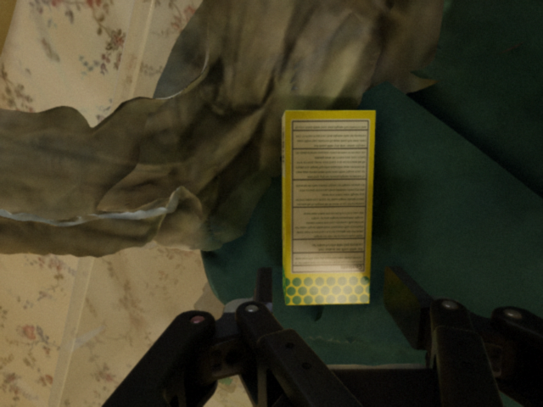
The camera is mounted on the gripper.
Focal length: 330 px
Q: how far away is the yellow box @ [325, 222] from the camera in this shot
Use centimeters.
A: 16.8 cm
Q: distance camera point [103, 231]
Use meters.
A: 0.127 m
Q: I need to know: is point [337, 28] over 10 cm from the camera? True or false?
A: true
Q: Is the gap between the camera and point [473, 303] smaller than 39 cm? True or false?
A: true
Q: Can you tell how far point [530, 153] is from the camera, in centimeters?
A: 13.0 cm
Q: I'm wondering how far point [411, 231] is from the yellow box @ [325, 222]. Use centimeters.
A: 4.8 cm
